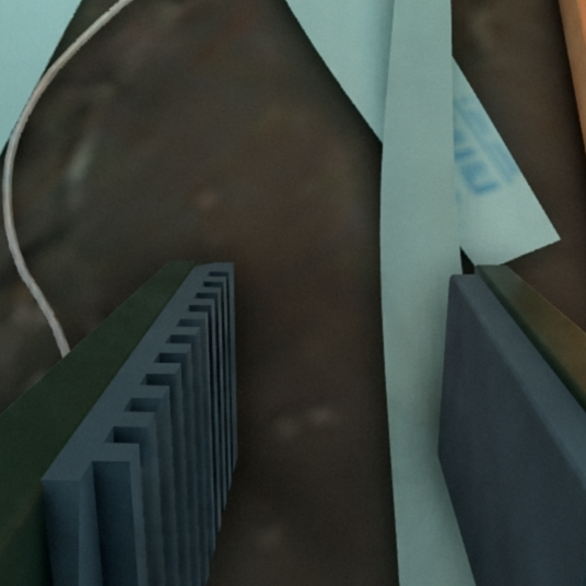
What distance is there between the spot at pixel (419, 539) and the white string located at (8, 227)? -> ~71 mm
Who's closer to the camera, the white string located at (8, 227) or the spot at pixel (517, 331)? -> The spot at pixel (517, 331)
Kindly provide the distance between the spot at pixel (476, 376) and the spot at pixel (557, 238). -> ~46 mm
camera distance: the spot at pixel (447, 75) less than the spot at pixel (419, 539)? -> No
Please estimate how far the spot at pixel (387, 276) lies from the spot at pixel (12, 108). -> ~64 mm
